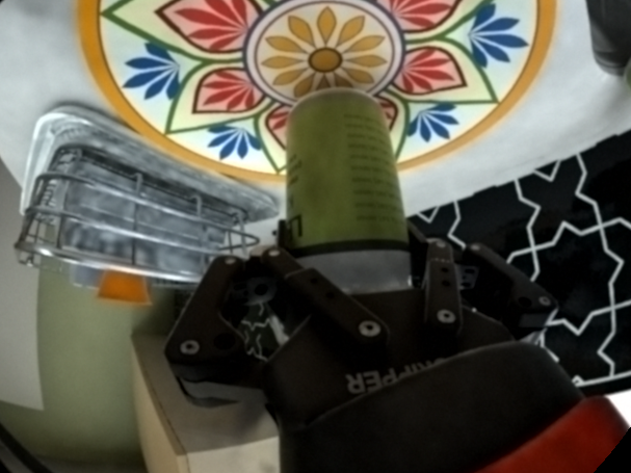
Seen from the wrist camera, the dish drying rack at pixel column 107, row 141 sits off the gripper axis vertically, at 56 mm up.
To reach the dish drying rack at pixel column 107, row 141, the hand has to go left.
